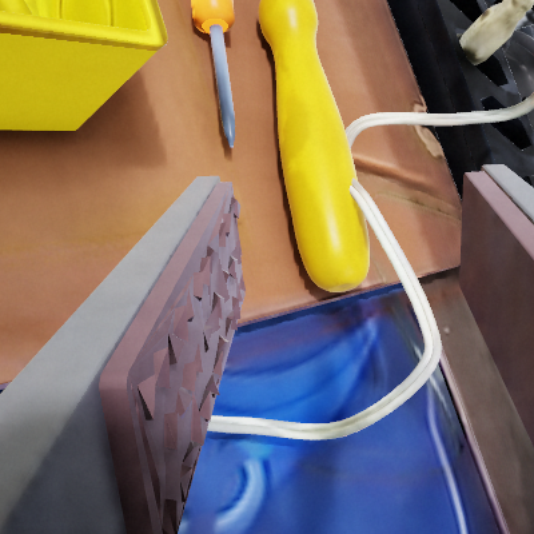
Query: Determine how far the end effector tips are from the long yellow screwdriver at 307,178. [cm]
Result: 8.9 centimetres
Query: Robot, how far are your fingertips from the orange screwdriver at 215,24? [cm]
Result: 12.5 centimetres
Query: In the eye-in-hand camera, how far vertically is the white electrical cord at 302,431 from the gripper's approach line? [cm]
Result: Down: 7.5 centimetres
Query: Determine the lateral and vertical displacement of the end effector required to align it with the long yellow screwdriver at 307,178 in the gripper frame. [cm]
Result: Left: 1.0 centimetres, then down: 1.4 centimetres
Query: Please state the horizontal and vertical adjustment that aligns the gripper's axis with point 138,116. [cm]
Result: Left: 5.7 centimetres, then up: 0.5 centimetres
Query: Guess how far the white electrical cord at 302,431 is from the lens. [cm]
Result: 17.1 centimetres
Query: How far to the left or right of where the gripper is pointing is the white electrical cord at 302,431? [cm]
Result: Left: 1.2 centimetres
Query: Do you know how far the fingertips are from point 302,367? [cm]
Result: 10.8 centimetres
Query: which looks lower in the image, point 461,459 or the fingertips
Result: Point 461,459
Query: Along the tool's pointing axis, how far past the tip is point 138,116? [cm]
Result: 8.5 centimetres
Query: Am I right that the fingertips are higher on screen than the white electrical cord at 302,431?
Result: Yes
